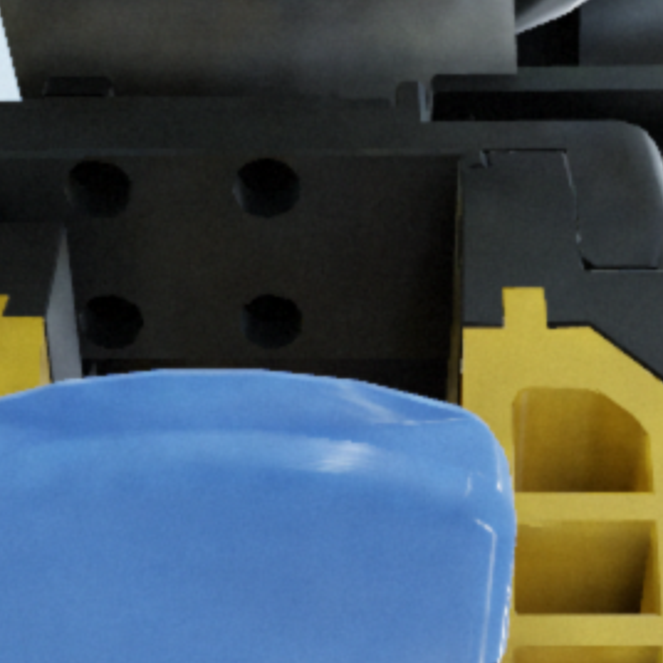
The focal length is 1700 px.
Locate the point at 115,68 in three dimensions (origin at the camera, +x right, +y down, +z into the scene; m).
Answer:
(-0.022, -0.027, 0.177)

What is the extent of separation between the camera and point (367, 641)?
0.288ft

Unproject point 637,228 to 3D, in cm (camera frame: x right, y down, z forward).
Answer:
(2.7, -0.9, 15.1)

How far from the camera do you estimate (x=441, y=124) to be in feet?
0.537

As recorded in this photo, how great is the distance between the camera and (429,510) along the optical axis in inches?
3.27

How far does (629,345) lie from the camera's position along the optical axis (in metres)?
0.144

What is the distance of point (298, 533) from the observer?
0.084 m

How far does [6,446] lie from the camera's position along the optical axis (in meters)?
0.086

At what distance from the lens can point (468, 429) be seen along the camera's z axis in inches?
3.44

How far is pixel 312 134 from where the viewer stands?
0.533ft

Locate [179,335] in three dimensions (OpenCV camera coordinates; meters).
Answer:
(-0.015, 0.000, 0.171)

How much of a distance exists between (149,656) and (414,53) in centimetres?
10.0

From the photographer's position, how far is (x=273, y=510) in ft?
0.272
